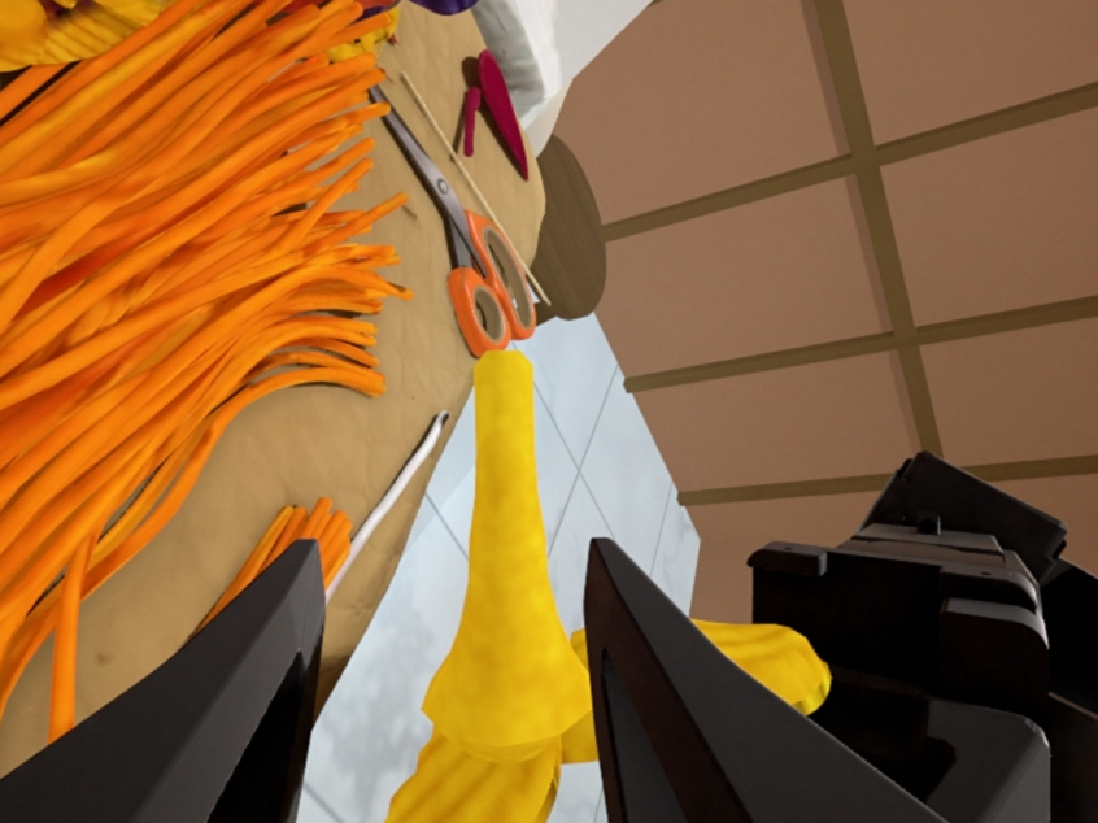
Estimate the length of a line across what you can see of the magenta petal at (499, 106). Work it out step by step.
True size ≈ 9.5 cm
Edges: (481, 50), (521, 171)
Apparent size = √((521 − 481)² + (171 − 50)²) = 127 px
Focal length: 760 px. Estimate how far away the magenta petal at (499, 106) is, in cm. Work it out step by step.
Depth = focal length × true size / apparent size = 760 × 9.5 / 127 = 56.9 cm
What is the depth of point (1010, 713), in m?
0.16
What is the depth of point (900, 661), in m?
0.19
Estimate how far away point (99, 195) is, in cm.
23.6
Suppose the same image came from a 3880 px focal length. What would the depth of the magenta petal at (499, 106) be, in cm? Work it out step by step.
Depth = focal length × true size / apparent size = 3880 × 9.5 / 127 = 290.2 cm
